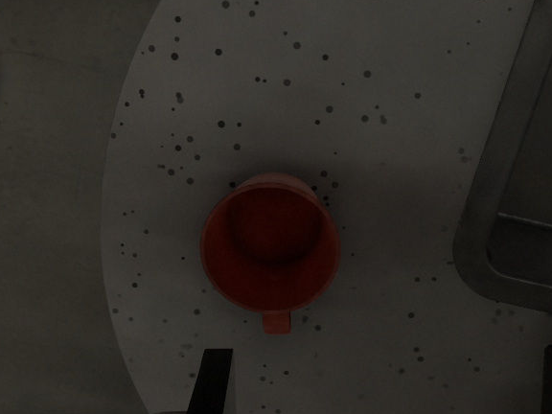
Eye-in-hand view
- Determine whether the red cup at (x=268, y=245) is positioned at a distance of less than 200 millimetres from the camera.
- nope
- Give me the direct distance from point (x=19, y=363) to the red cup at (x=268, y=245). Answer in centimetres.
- about 82.7 centimetres
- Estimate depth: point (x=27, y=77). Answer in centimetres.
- about 84.2 centimetres
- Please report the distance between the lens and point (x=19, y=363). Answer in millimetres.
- about 984 millimetres
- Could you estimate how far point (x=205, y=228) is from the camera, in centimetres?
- about 25.4 centimetres
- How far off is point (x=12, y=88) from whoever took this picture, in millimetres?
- about 848 millimetres
